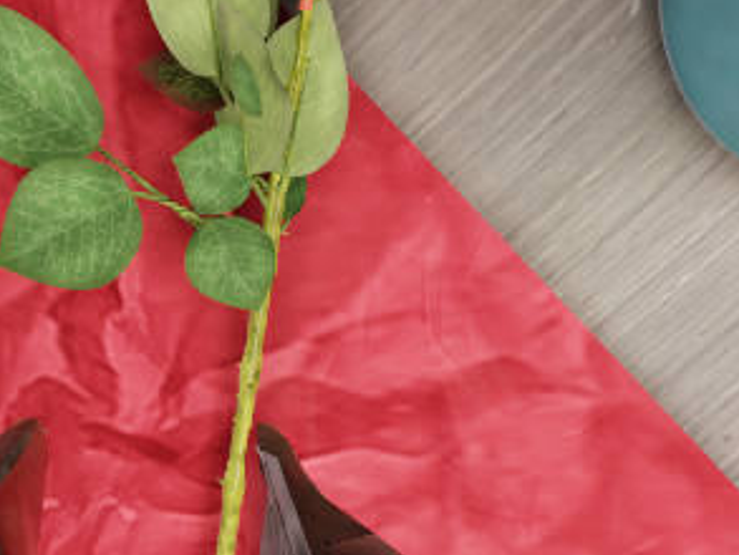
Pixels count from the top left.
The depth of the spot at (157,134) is 23.3 cm.
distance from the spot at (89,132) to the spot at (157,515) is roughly 10.6 cm
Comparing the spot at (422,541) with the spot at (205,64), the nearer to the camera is the spot at (205,64).
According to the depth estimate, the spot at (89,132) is 20.6 cm from the camera.
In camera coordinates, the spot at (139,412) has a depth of 24.5 cm.
